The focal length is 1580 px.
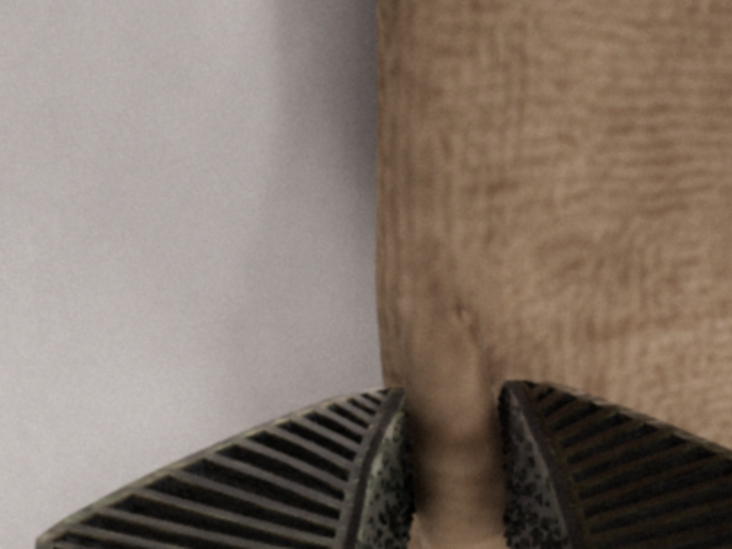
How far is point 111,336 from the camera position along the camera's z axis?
19.6 centimetres

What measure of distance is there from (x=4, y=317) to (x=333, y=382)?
0.041 metres

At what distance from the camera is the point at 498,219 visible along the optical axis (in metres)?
0.170

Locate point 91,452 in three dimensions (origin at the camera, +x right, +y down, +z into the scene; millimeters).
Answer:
(-35, 23, 202)

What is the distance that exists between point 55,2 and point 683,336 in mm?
82

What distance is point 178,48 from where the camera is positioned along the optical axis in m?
0.182

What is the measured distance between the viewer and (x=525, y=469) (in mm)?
154

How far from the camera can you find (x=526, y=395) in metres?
0.161

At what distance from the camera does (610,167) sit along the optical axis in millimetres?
175

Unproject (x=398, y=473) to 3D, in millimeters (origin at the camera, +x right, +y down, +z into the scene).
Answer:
(3, 20, 158)

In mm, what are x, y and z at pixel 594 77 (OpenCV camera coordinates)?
(25, -21, 172)

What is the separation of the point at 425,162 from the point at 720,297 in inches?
1.69

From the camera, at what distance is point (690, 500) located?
0.138 metres

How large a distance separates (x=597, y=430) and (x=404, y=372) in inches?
0.92

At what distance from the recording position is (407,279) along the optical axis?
0.169m

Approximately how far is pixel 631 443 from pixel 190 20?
7.1 cm

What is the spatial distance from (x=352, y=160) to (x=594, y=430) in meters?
0.051

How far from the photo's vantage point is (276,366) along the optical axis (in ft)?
0.654
